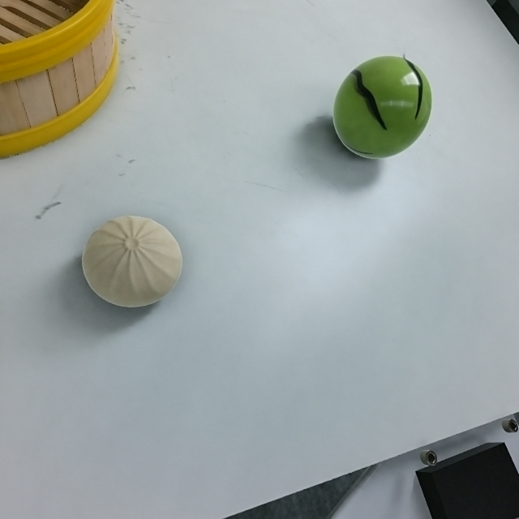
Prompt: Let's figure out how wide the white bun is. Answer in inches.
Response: 2.0 inches

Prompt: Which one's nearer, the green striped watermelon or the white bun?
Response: the white bun

